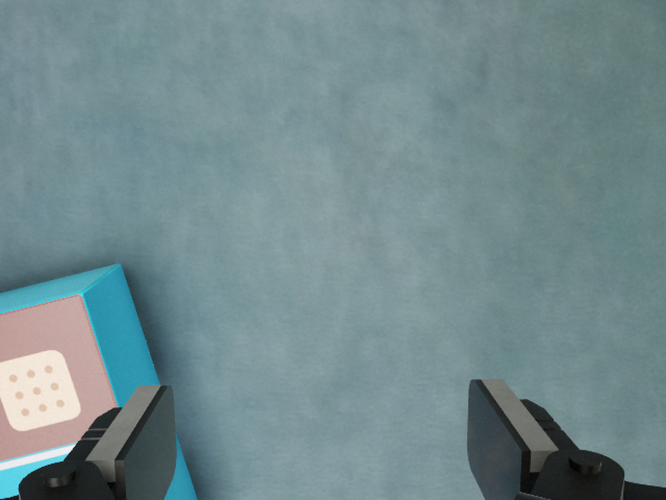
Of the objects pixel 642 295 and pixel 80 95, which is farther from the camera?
pixel 642 295

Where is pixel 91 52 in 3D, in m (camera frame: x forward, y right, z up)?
(0.275, -0.104, 0.084)

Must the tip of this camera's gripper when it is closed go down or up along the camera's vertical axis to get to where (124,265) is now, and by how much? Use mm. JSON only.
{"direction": "up", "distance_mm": 33}

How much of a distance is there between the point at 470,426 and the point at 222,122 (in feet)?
0.60

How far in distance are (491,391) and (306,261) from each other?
0.17m

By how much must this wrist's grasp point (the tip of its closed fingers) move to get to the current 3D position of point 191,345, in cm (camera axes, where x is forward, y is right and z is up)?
(14.9, -6.3, -0.5)

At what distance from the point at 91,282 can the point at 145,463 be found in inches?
5.73

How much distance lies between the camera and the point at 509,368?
30.7 centimetres

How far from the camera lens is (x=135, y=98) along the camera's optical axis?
10.99 inches

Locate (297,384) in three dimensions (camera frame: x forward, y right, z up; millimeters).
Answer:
(304, -17, -64)

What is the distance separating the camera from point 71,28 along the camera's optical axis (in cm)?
27.3

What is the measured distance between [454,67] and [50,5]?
0.573 feet

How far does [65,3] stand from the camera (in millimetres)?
272

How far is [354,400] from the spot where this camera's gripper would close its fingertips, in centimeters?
16.0

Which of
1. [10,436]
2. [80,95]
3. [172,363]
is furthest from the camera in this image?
[172,363]

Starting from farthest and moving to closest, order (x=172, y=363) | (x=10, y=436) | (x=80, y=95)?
(x=172, y=363) → (x=80, y=95) → (x=10, y=436)

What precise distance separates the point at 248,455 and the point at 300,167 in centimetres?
14.0

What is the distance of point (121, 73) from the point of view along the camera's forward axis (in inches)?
10.92

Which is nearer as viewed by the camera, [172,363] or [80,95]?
[80,95]

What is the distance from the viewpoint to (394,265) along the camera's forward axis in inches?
11.66

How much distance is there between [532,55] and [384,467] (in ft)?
0.67

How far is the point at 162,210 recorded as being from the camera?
28.8 cm

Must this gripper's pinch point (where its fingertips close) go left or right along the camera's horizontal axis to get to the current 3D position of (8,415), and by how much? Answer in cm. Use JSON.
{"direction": "left", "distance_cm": 12.0}

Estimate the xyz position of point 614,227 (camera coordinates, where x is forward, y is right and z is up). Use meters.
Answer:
(0.298, 0.130, 0.010)

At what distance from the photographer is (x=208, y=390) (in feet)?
0.99

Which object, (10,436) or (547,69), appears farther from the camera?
(547,69)

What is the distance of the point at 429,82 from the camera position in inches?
11.16
